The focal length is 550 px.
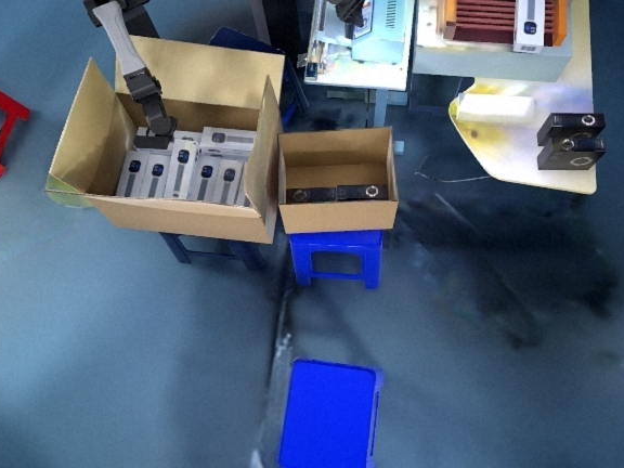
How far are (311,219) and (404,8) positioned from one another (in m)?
0.693

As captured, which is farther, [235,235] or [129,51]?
[235,235]

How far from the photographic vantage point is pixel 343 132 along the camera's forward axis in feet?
5.279

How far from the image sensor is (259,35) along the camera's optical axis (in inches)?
95.31

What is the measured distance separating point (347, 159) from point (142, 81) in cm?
66.0

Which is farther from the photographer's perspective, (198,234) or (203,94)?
(198,234)

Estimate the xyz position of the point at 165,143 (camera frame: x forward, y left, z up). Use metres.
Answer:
(1.554, 0.409, 0.252)

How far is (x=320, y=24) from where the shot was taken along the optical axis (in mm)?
1681

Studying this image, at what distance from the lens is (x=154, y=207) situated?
1611mm

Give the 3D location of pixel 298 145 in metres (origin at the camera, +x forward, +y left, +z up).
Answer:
(1.677, 0.041, 0.268)

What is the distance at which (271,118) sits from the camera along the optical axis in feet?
5.285

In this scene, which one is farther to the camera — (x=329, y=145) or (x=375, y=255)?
(x=375, y=255)

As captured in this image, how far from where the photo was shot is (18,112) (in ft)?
8.109

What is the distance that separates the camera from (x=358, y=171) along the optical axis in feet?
5.934

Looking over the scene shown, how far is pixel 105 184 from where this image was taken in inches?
68.92

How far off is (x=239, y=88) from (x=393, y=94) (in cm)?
92.7

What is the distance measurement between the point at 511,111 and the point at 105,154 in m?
1.259
